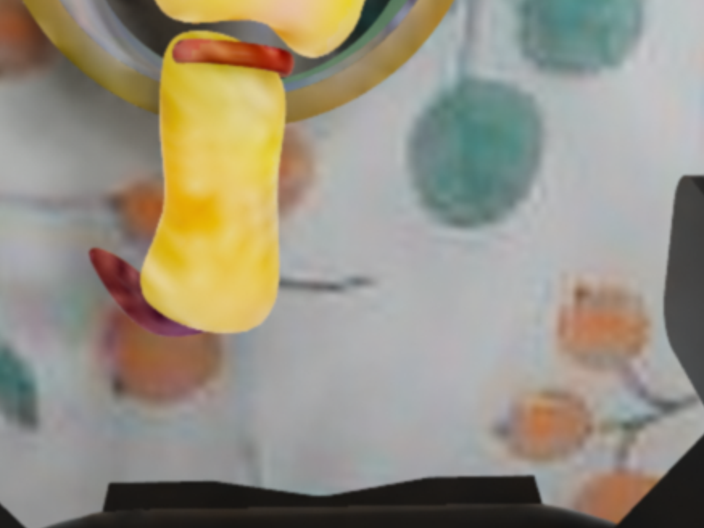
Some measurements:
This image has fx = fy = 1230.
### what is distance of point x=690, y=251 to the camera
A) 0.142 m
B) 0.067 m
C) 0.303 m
A)

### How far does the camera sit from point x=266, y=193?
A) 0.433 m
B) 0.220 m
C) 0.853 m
B)

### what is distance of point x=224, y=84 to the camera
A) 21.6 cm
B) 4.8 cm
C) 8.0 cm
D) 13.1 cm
A)

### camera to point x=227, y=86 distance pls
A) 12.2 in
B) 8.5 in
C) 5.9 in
B)

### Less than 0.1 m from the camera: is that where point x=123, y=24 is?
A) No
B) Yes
A)

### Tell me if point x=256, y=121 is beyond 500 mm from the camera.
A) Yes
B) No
B)

